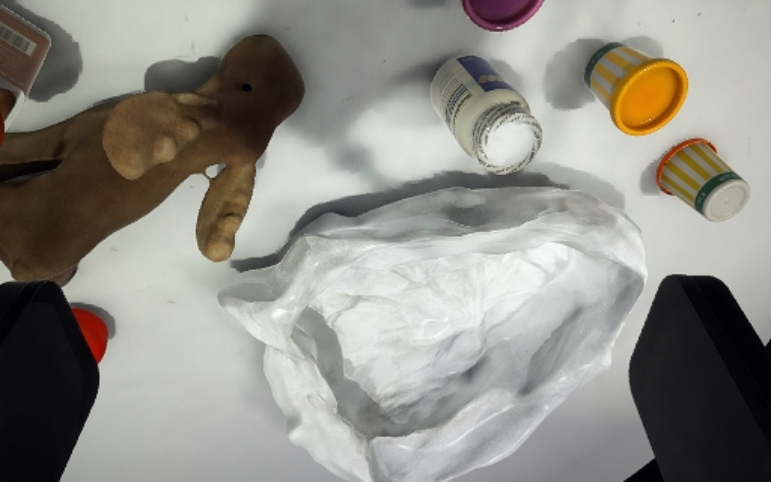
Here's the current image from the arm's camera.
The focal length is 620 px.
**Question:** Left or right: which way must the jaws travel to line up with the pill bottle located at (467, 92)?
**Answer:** For the pill bottle located at (467, 92), it's right.

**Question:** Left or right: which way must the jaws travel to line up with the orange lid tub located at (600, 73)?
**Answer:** For the orange lid tub located at (600, 73), it's right.

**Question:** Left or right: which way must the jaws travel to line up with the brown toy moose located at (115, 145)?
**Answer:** For the brown toy moose located at (115, 145), it's left.

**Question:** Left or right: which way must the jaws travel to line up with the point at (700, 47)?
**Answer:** For the point at (700, 47), it's right.

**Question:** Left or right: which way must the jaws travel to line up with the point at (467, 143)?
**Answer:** For the point at (467, 143), it's right.

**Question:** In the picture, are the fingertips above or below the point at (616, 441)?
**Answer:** In the picture, the fingertips are above the point at (616, 441).

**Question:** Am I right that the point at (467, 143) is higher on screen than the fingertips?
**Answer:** Yes.

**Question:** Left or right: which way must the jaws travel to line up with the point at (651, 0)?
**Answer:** For the point at (651, 0), it's right.

